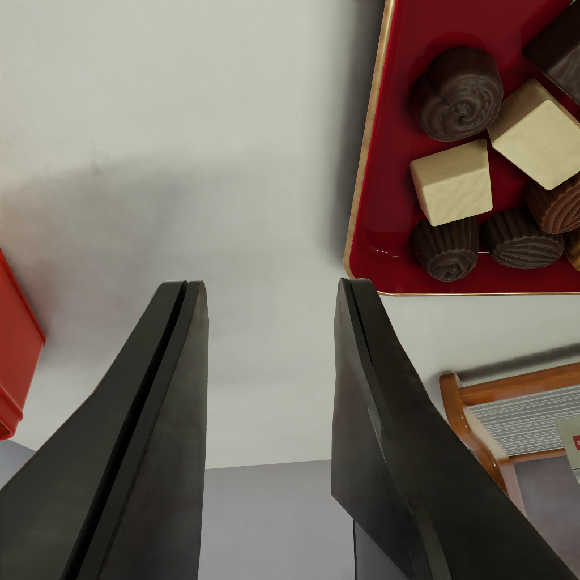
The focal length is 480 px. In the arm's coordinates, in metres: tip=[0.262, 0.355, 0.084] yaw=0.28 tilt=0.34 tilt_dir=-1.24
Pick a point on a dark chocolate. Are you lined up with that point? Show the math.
Dark chocolate: at (436, 99)
Spot straight below the gripper: (271, 44)
Error right in the image ≈ 0.050 m
Error up in the image ≈ -0.009 m
Image right, in the arm's axes = (cos(yaw), sin(yaw)) = (cos(0.28), sin(0.28)) = (0.961, 0.276)
Image up, in the arm's axes = (-sin(yaw), cos(yaw)) = (-0.276, 0.961)
Move = error right · image right + error up · image up = 0.050 · (0.961, 0.276) + (-0.009) · (-0.276, 0.961) = (0.051, 0.005) m
Goal = tip + move = (0.262, 0.355) + (0.051, 0.005) = (0.313, 0.360) m
Length of the move = √(0.051² + 0.005²) = 0.051 m
Lined up (within 0.02 m)? 0.051 ≥ 0.02, so no
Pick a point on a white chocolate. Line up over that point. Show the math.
White chocolate: at (545, 154)
Spot straight below the gripper: (271, 44)
Error right in the image ≈ 0.094 m
Error up in the image ≈ -0.031 m
Image right, in the arm's axes = (cos(yaw), sin(yaw)) = (cos(0.28), sin(0.28)) = (0.961, 0.276)
Image up, in the arm's axes = (-sin(yaw), cos(yaw)) = (-0.276, 0.961)
Move = error right · image right + error up · image up = 0.094 · (0.961, 0.276) + (-0.031) · (-0.276, 0.961) = (0.099, -0.004) m
Goal = tip + move = (0.262, 0.355) + (0.099, -0.004) = (0.361, 0.351) m
Length of the move = √(0.099² + (-0.004)²) = 0.099 m
Lined up to begin with (within 0.02 m)? 0.099 ≥ 0.02, so no
